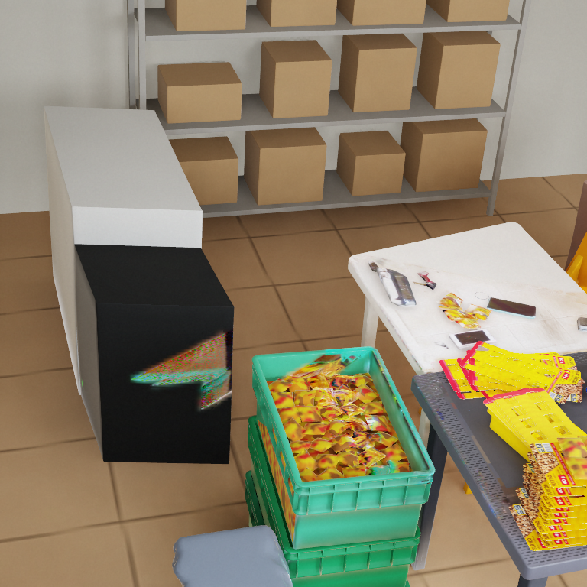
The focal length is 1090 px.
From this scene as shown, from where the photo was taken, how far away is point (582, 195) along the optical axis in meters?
4.455

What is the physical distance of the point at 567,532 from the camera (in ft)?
8.876

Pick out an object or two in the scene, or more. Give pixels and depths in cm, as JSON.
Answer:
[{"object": "fanned yellow cards", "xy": [478, 383], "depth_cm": 326.1}, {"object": "loose snack bags", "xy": [326, 397], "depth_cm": 330.2}, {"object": "green plastic crate", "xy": [323, 526], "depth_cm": 300.1}]

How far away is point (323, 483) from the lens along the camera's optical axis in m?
2.895

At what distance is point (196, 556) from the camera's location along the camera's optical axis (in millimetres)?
2915

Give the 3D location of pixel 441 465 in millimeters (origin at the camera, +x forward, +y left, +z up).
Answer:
(3379, -457, -530)

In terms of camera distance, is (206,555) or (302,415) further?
(302,415)

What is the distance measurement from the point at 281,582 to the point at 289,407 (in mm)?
585

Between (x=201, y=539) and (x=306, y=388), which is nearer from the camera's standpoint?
(x=201, y=539)

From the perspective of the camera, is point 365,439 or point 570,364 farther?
point 570,364

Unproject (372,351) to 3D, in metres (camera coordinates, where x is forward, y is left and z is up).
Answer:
(3.429, -0.248, -0.181)

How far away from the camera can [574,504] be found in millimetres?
2640

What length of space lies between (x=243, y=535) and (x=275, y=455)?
0.959ft

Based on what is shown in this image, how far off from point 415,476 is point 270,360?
0.651m

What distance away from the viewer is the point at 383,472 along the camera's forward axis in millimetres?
3026

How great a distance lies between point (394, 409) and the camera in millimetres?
3240

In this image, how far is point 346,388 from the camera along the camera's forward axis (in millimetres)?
3336

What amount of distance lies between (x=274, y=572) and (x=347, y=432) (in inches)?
19.07
